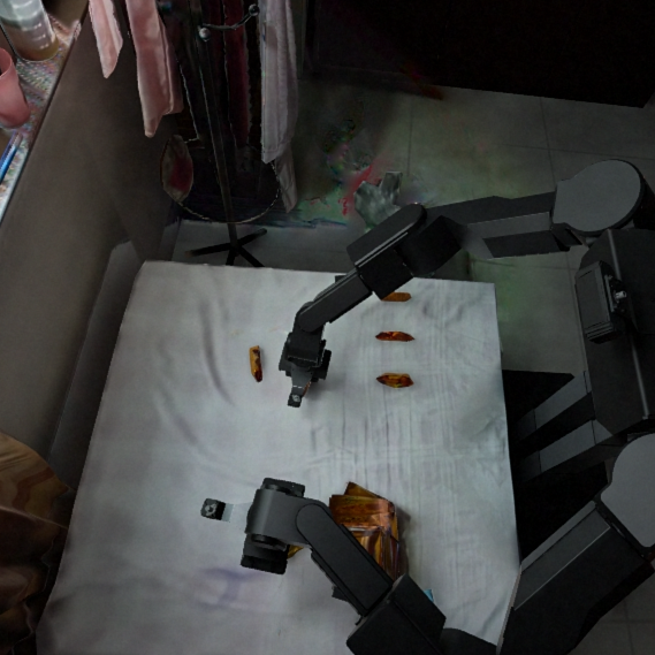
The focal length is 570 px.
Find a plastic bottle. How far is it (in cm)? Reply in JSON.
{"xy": [33, 28], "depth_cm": 102.2}
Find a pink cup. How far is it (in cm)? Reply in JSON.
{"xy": [9, 103], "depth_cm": 96.3}
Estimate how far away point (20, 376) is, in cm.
106.6
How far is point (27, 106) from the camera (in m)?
1.005
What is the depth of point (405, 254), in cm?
106.9
